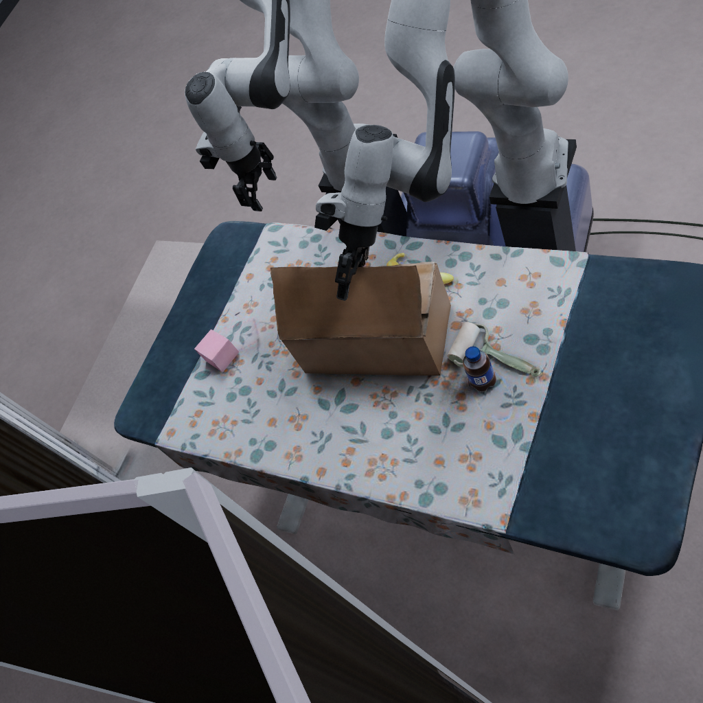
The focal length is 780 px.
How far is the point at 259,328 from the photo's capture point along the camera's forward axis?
202.2 centimetres

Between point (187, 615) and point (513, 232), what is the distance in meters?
1.366

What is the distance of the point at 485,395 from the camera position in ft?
5.619

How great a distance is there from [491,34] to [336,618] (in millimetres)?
1207

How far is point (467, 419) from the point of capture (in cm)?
169.7

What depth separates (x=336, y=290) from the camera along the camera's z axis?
1675 mm

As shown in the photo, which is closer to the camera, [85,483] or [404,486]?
[404,486]

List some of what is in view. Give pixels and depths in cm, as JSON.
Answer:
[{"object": "dark cola bottle", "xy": [476, 375], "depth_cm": 165.1}, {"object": "pink cube block", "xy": [211, 344], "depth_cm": 196.3}, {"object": "brown cardboard box", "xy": [380, 307], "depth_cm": 165.2}, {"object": "lint roller", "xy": [459, 343], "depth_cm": 175.3}]

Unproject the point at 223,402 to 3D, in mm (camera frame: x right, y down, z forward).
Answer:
(-319, 127, 1936)

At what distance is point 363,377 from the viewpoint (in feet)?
6.034

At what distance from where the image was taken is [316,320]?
1.717 metres

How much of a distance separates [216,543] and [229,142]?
1.188 m

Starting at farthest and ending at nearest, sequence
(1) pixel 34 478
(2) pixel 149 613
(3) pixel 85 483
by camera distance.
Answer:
(3) pixel 85 483 > (1) pixel 34 478 > (2) pixel 149 613

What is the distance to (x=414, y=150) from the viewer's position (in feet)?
4.925

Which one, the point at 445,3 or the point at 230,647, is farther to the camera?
the point at 445,3

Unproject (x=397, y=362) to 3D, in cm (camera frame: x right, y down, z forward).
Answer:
(10.5, 2.6, 176.3)

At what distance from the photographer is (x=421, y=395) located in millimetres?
1764

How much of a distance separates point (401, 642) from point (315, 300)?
2.576 ft
